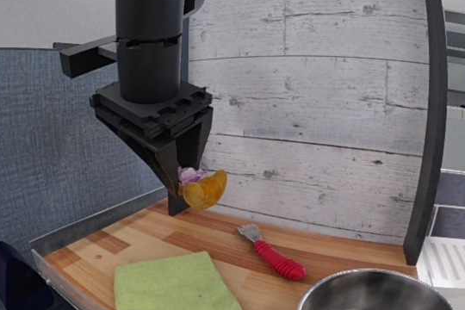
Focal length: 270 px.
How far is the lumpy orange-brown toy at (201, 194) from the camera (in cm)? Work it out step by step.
Real size ≈ 3.9 cm
Edges: (200, 209), (203, 171)
Size in the image = √((203 − 200)² + (209 − 171)²) = 38 px
Depth = focal length × real size / size in the image = 270 × 3.9 / 38 = 27.7 cm
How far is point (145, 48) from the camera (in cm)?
18.2
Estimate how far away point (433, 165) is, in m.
0.222
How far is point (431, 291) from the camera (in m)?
0.144
